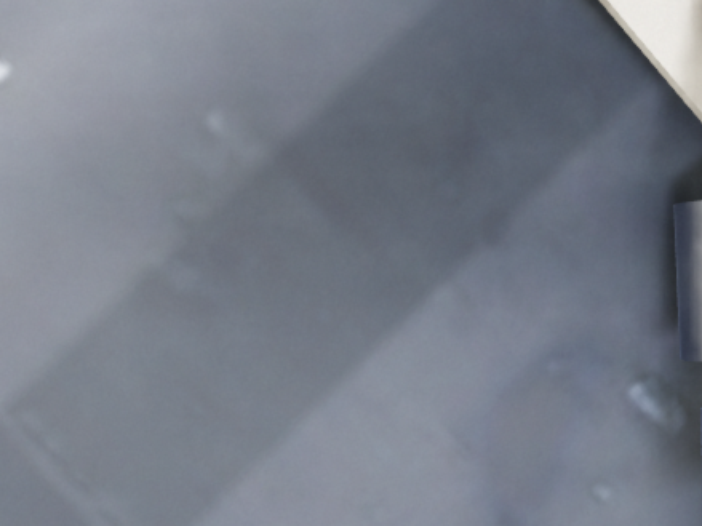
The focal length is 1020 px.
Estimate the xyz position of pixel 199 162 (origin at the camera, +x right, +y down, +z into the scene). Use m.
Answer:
(-0.020, -0.014, 0.137)

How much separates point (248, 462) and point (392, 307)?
1.24 inches

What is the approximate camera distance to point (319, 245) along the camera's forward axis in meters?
0.15

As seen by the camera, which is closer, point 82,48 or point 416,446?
point 82,48

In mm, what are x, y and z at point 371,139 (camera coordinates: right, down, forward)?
(3, -17, 145)

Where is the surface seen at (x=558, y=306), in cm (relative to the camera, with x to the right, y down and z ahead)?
(3.3, 0.7, 16.4)

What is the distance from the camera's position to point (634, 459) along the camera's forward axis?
17.6 centimetres

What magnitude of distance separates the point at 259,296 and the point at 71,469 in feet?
0.12

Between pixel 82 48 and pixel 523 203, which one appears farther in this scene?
pixel 523 203

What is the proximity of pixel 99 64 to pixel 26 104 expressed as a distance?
1.1 cm

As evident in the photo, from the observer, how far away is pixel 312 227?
0.476 feet

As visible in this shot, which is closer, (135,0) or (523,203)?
(135,0)

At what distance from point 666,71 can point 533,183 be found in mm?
26

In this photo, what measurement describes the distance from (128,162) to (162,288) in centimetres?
1.8

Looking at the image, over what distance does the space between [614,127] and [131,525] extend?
9.4 cm

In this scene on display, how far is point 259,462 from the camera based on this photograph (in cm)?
15.0

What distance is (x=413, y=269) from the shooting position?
15.2cm

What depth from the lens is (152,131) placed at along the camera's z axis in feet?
0.44

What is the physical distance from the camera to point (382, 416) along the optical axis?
15.6cm

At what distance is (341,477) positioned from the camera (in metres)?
0.16

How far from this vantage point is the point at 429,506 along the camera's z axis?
6.42 inches
